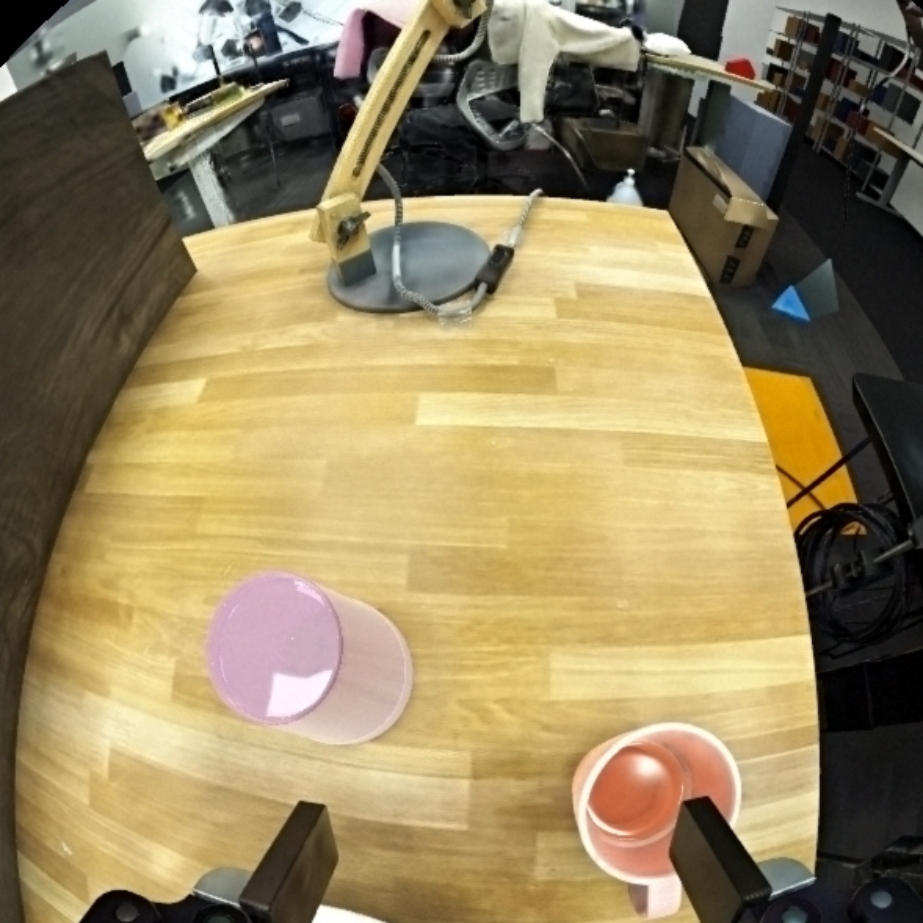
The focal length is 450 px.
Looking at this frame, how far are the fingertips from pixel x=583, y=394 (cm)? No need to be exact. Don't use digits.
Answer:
Twenty-five centimetres
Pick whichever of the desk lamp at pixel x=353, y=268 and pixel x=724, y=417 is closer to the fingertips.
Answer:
Pixel x=724, y=417
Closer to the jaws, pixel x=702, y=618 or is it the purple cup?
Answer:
The purple cup
